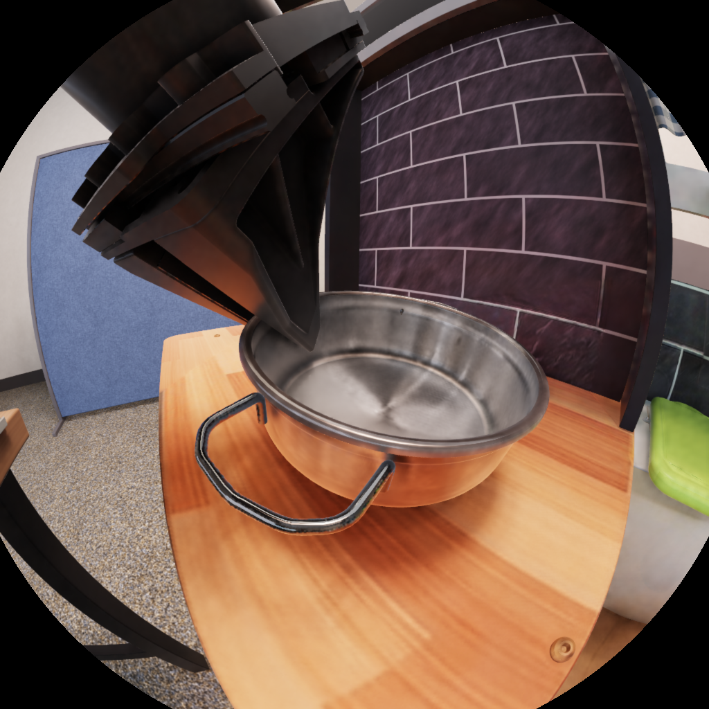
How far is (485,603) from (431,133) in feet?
1.099

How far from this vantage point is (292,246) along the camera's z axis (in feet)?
0.258

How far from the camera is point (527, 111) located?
12.8 centimetres

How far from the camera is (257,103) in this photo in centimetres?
2.1

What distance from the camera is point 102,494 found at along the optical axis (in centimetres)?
52.4

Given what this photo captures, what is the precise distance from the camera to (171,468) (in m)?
0.084

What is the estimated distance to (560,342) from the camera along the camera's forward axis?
16.6 centimetres

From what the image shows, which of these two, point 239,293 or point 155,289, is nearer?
point 239,293

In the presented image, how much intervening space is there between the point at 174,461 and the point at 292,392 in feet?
0.191

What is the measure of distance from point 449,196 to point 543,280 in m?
0.118

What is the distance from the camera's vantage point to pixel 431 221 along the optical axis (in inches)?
9.52

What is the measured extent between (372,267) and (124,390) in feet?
4.447

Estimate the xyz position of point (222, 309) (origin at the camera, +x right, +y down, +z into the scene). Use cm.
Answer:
(-4.3, -1.5, 8.2)

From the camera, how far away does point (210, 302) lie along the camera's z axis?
0.076 meters

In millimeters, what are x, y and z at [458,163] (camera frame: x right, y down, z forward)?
(96, -176, 198)

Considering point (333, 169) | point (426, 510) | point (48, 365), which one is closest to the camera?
point (426, 510)

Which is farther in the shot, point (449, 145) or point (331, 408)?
point (449, 145)

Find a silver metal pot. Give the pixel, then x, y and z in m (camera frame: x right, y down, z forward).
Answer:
(452, 383), at (0.045, 0.013, 0.120)
